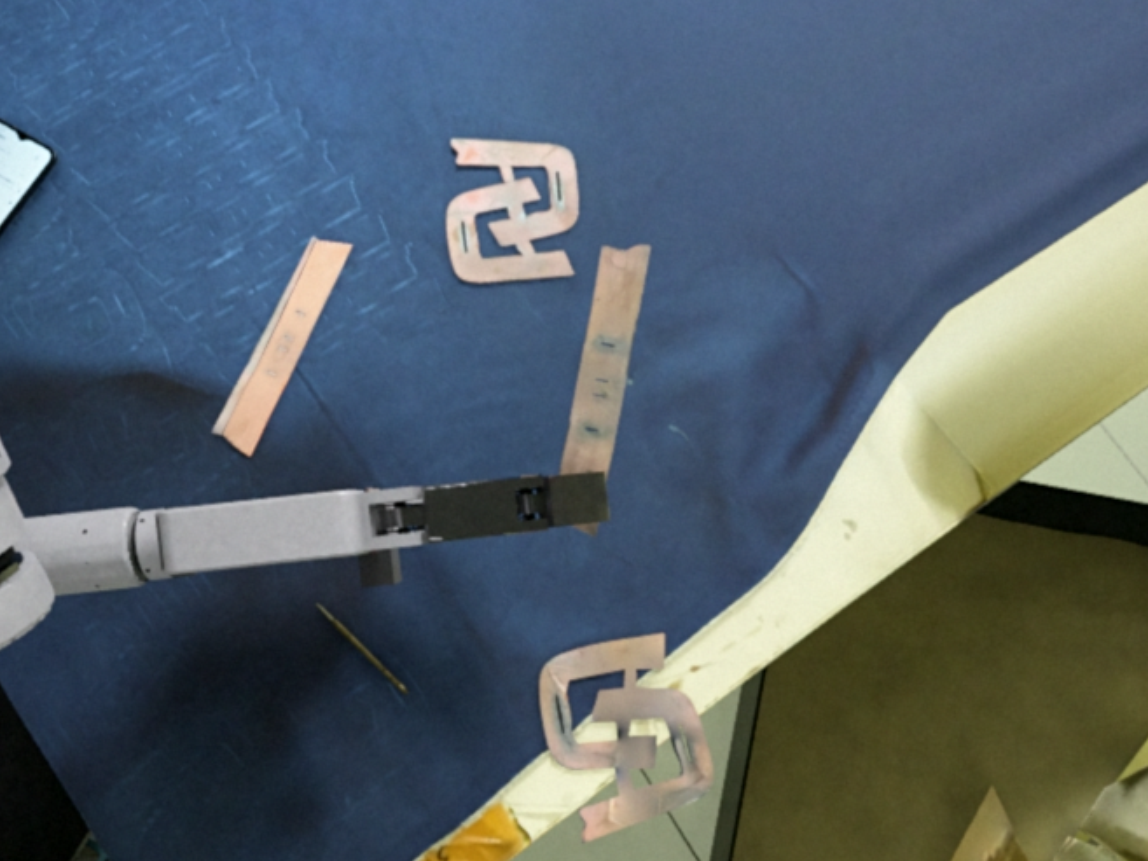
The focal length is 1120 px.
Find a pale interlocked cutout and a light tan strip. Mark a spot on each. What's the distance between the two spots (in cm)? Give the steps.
Pale interlocked cutout: at (640, 657), depth ≈ 84.8 cm
Light tan strip: at (308, 299), depth ≈ 93.3 cm
Offset across the image ≈ 39.6 cm
Depth offset = 93.3 − 84.8 = 8.5 cm
Distance = √(offset across the image² + depth offset²) = √(39.6² + 8.5²) = 40.5 cm
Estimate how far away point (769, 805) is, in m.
1.19
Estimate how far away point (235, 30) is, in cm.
100.1
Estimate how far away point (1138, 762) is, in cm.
116.4
